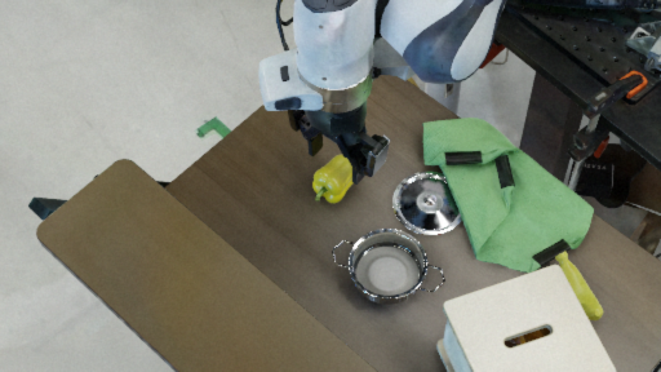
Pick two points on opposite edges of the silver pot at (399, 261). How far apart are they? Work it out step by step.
Real size: about 10.1 cm
Endpoints: (359, 290), (418, 241)
Size in the image = sqrt((418 - 359)^2 + (290 - 241)^2) = 77 px
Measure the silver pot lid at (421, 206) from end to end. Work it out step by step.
Real size: about 8.1 cm
Endpoints: (397, 217), (451, 194)
Size in the image = sqrt((451 - 397)^2 + (217 - 194)^2) = 59 px
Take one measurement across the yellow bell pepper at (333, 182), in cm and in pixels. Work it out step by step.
Real size: about 6.0 cm
Endpoints: (333, 157), (333, 202)
Size in the image = 202 - 157 = 45 px
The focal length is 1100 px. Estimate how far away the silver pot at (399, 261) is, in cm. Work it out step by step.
Depth = focal length * real size / size in the image = 1100 * 10.1 / 77 = 144.3 cm
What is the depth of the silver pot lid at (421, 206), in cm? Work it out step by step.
Depth = focal length * real size / size in the image = 1100 * 8.1 / 59 = 151.0 cm
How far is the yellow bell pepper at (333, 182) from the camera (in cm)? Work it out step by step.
Depth = focal length * real size / size in the image = 1100 * 6.0 / 45 = 146.7 cm
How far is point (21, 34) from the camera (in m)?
2.545
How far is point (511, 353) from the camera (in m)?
1.220
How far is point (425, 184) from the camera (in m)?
1.468
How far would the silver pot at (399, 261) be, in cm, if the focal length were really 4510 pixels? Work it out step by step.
Depth = focal length * real size / size in the image = 4510 * 10.1 / 77 = 591.6 cm
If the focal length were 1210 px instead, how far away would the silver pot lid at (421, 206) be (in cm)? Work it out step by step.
Depth = focal length * real size / size in the image = 1210 * 8.1 / 59 = 166.1 cm
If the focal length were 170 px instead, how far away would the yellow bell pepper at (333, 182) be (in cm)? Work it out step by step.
Depth = focal length * real size / size in the image = 170 * 6.0 / 45 = 22.7 cm
